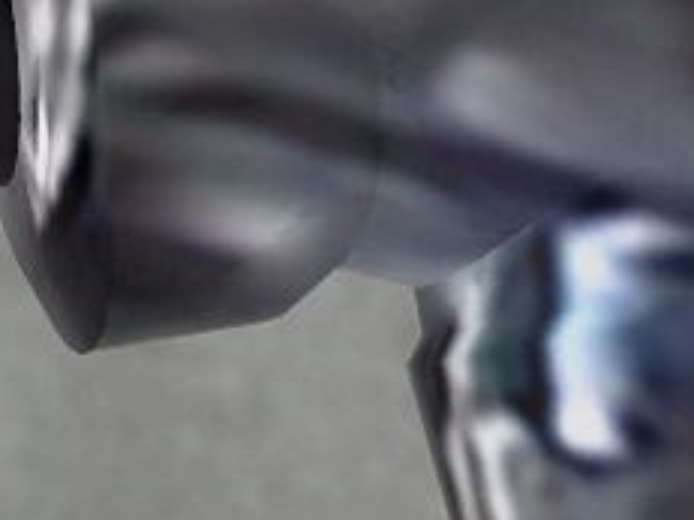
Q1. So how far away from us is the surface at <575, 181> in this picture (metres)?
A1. 0.104

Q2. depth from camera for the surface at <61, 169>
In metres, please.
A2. 0.094

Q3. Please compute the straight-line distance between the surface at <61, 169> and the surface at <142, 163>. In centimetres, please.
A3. 0.6

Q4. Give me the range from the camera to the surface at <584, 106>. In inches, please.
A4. 4.0

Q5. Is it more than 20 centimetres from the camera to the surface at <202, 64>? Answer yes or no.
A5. no

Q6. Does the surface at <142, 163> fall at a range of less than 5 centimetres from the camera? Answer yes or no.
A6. no

